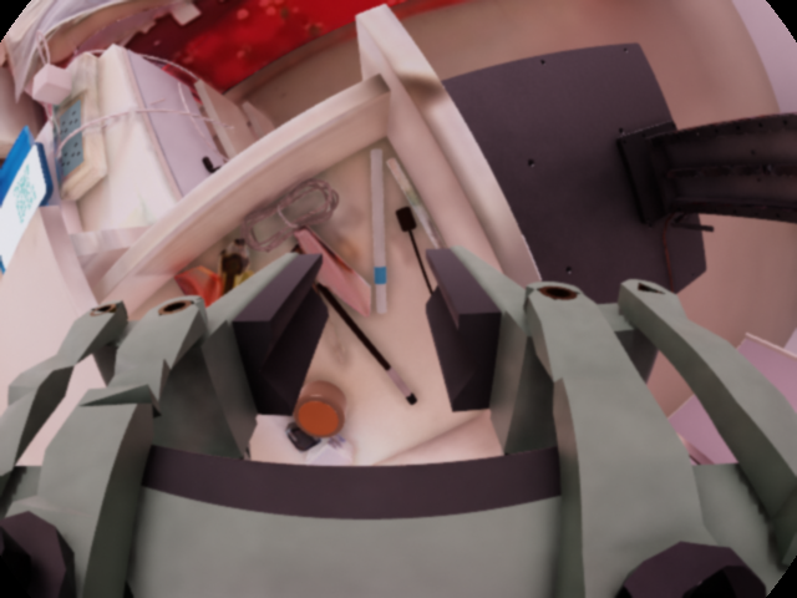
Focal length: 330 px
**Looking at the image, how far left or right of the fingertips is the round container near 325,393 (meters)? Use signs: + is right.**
-0.047

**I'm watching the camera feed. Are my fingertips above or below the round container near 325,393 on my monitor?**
above

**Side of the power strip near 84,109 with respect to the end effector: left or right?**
left

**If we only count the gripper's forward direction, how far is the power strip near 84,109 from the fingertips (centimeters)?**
14.3

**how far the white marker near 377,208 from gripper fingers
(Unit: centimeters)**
14.2

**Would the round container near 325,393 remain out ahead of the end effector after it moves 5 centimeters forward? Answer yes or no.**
yes

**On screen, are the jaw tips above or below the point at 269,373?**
above

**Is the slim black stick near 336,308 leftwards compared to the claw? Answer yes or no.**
yes

